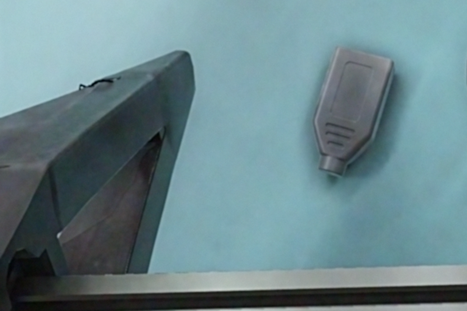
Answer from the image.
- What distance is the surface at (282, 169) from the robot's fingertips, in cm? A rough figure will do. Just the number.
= 5
